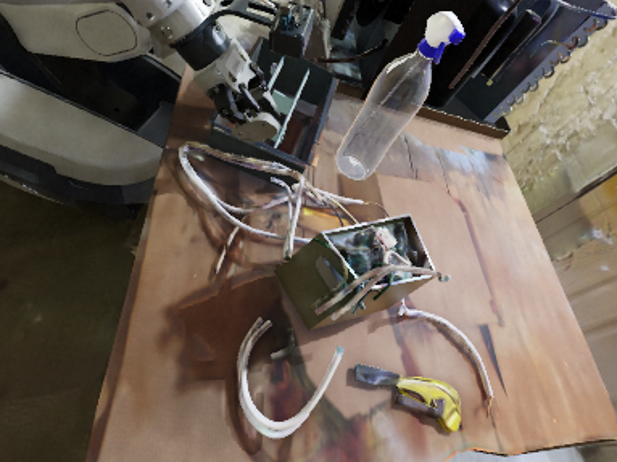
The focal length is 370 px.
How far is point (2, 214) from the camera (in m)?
1.102
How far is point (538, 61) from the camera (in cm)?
80.4
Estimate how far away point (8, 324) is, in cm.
97.2
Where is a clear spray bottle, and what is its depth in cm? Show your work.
Location: (379, 119)
Opposite edges: (344, 173), (423, 55)
Span in pixels = sqrt((423 - 344)^2 + (173 - 55)^2) = 142 px
Physical span ≈ 23.1 cm
Distance from the camera = focal length * physical span / span in pixels = 370 * 23.1 / 142 = 60.2 cm
